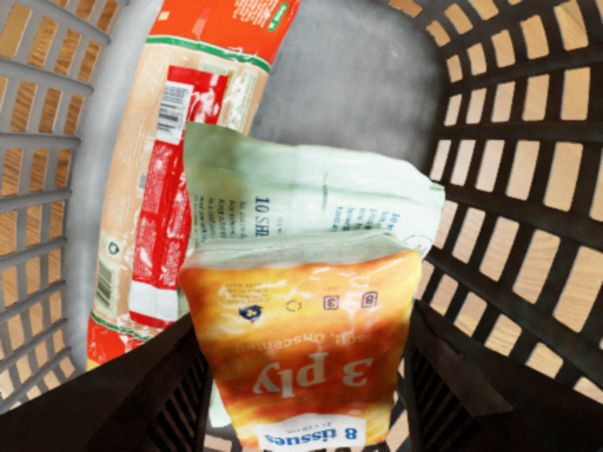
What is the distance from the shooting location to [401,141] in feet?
0.627

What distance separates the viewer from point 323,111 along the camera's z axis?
184 millimetres

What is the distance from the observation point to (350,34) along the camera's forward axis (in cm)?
17.3

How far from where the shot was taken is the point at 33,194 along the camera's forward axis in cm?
13.2

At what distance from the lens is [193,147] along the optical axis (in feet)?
0.256

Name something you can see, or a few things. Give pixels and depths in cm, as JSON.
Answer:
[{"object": "orange tissue pack", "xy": [259, 311], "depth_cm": 6.1}, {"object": "wet wipes packet", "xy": [234, 164], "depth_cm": 7.9}]

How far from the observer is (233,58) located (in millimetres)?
137

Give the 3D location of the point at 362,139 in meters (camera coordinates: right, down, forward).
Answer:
(0.039, -0.056, 0.189)

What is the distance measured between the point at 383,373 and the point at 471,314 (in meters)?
0.240

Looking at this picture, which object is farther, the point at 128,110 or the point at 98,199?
the point at 98,199

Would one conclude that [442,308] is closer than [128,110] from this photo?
No

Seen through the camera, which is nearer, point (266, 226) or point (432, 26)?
point (266, 226)

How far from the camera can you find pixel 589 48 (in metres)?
0.064

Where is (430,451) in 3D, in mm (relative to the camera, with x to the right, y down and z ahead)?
(36, 63, 63)

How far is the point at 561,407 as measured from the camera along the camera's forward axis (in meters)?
0.031

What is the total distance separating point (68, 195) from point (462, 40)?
0.896 ft

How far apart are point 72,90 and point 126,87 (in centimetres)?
4.1

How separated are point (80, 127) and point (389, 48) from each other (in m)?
0.216
